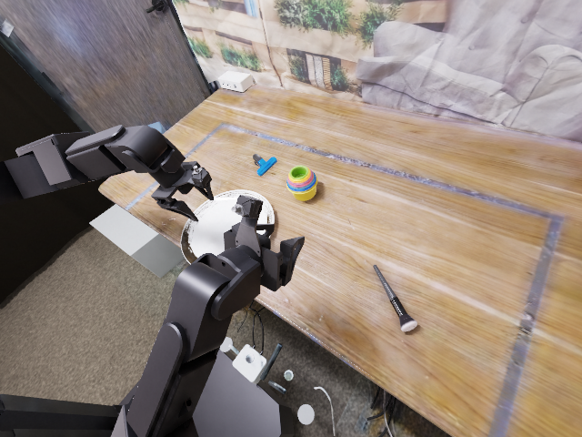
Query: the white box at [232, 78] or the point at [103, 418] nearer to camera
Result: point at [103, 418]
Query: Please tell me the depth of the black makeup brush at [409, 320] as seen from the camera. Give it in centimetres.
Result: 52.2
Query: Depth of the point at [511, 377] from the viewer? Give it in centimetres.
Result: 46.6
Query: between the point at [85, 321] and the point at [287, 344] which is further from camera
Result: point at [85, 321]
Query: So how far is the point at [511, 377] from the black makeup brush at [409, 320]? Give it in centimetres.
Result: 16.9
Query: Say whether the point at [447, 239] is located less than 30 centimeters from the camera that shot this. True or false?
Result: False
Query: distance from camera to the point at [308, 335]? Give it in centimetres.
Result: 57.5
